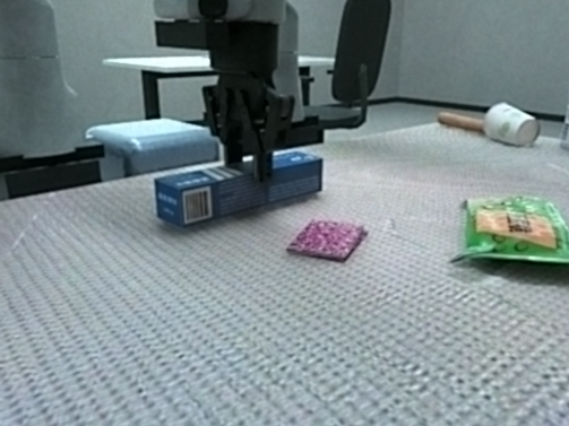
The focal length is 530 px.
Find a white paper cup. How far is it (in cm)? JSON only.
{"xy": [499, 122], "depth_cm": 101.1}
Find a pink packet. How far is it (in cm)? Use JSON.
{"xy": [332, 234], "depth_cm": 53.3}
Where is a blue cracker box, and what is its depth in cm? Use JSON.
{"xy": [191, 198], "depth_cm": 54.0}
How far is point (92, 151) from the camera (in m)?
0.85
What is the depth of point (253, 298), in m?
0.42
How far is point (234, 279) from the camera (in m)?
0.45
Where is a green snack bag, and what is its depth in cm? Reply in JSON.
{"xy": [542, 235], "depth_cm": 48.8}
